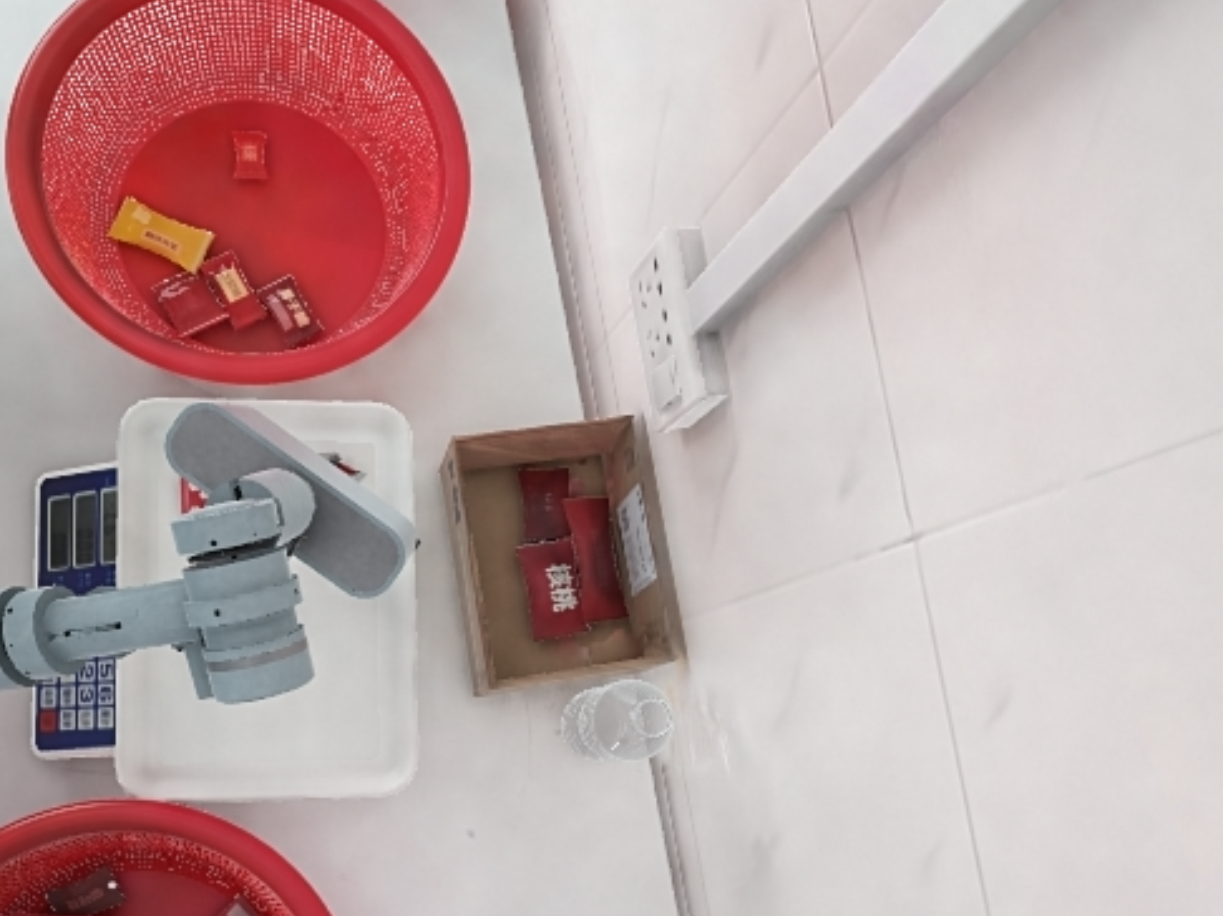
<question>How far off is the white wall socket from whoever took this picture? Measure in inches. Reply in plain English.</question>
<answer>The white wall socket sits about 31.4 in away.</answer>
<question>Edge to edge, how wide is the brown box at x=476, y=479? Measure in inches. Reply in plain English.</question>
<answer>It's about 6.5 in across.</answer>
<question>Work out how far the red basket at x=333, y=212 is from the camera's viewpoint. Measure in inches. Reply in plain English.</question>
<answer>Depth: 40.3 in.</answer>
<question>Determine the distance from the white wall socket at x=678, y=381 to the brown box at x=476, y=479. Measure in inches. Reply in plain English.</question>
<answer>Estimated: 10.5 in.</answer>
